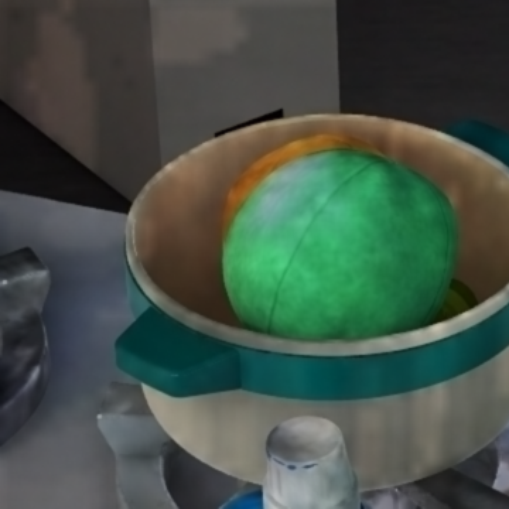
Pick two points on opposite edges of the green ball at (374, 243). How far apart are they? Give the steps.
True span ≈ 6.6 cm
Endpoints: (225, 243), (457, 243)
Apparent span = 457 − 225 = 232 px
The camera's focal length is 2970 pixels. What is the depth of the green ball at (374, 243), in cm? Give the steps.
Distance from the camera = focal length × true span / apparent span = 2970 × 6.6 / 232 = 84.5 cm
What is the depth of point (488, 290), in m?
0.93
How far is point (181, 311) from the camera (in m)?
0.84
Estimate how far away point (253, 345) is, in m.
0.83
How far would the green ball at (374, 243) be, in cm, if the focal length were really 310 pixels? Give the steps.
Distance from the camera = focal length × true span / apparent span = 310 × 6.6 / 232 = 8.8 cm
